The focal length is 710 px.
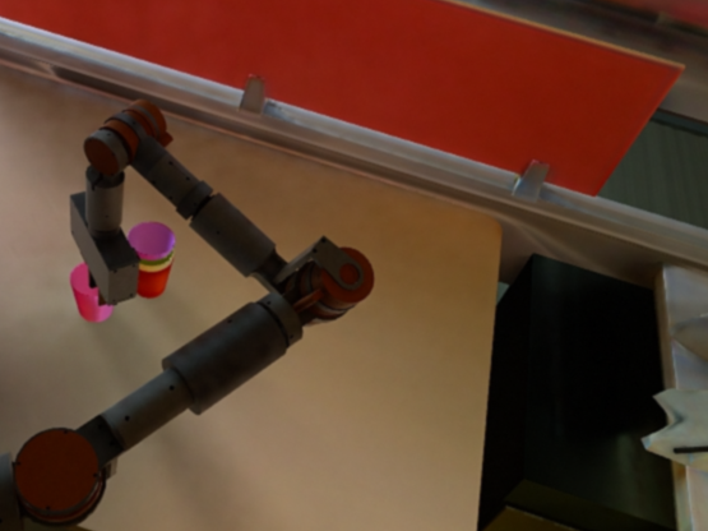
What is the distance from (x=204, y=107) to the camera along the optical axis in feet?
4.964

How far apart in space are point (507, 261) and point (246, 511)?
911 millimetres

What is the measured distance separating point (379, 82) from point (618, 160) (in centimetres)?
48.8

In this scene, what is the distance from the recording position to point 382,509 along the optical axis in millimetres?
1025

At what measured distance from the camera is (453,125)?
4.855ft

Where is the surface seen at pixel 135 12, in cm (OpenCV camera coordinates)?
(-44.7, -52.0, 142.1)

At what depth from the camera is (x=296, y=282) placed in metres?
0.835

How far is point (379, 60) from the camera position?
4.622 ft

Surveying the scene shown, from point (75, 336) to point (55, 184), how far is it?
0.364 m

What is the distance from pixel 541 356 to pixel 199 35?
36.78 inches

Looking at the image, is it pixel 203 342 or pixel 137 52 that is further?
pixel 137 52

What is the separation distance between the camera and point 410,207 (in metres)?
1.498

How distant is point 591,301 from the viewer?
5.113 ft

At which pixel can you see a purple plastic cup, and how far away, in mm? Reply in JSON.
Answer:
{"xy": [162, 239], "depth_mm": 1141}

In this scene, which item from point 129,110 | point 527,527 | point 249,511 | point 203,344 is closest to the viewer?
point 203,344

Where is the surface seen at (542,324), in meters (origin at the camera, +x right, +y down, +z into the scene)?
(0.372, 0.121, 1.477)

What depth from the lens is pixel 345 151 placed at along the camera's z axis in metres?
1.528
